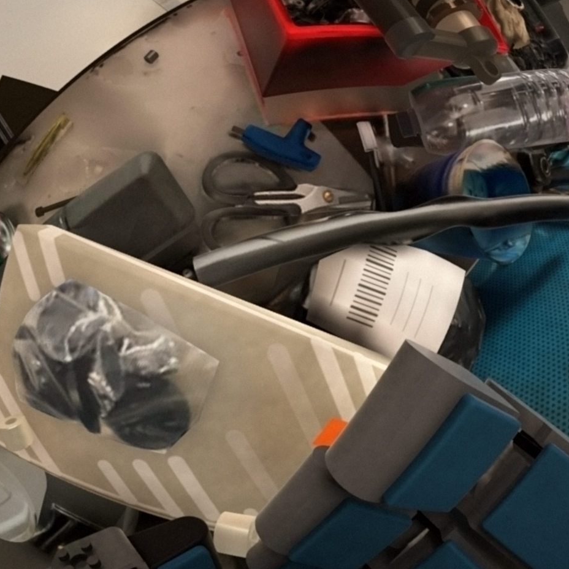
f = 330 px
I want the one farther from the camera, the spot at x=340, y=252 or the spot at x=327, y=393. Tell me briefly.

Farther: the spot at x=340, y=252

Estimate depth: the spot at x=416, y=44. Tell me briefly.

Looks like 16.1 cm.

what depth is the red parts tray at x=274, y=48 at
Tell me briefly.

Depth: 21.2 cm.

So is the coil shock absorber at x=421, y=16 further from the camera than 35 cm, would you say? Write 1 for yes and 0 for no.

0

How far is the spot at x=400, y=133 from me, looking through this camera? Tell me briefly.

Estimated at 33.8 cm.

